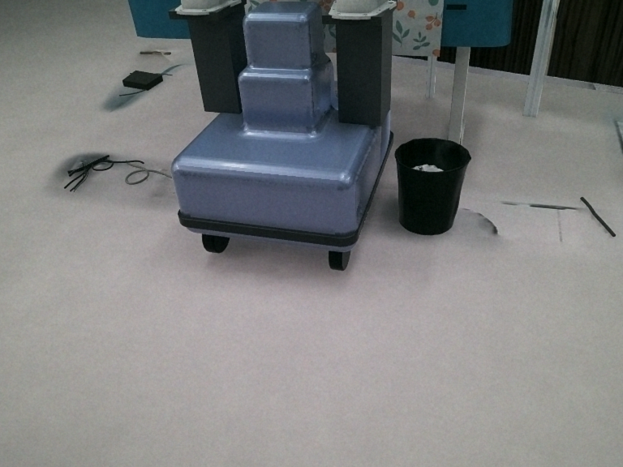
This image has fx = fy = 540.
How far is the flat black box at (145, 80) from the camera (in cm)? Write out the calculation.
Real size ≈ 21.8 cm
Opposite edges: (125, 77), (158, 83)
Size in pixels = sqrt((158 - 125)^2 + (83 - 77)^2) = 34 px
Depth = focal length * real size / size in pixels = 540 * 21.8 / 34 = 346.2 cm
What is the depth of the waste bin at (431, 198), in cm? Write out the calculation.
Real size ≈ 34.9 cm
Opposite edges: (432, 137), (432, 234)
Size in pixels = 234 - 137 = 97 px
Depth = focal length * real size / size in pixels = 540 * 34.9 / 97 = 194.3 cm
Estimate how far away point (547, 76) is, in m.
2.478
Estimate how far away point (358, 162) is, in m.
1.568
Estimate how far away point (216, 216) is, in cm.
168.2
